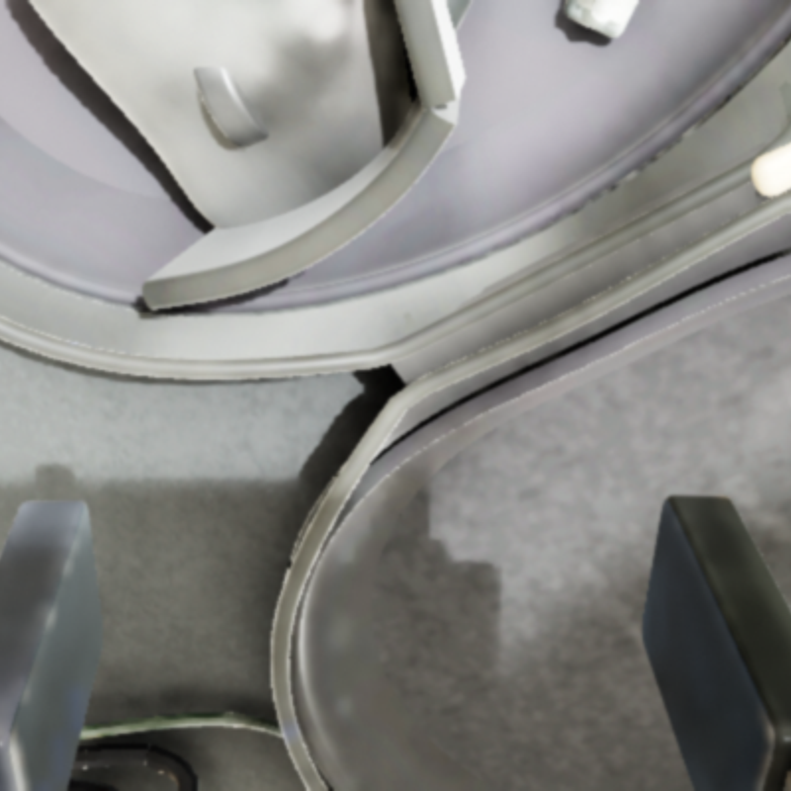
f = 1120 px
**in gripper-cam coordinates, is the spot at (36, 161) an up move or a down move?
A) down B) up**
B

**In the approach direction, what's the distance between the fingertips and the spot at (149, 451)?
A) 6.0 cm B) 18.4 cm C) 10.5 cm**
C

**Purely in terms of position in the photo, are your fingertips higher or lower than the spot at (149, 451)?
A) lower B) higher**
A

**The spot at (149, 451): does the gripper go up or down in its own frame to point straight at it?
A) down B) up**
A

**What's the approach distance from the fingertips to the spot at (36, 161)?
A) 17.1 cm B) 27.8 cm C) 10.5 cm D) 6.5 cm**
C

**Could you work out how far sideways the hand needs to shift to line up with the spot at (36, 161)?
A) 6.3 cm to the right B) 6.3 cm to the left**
B

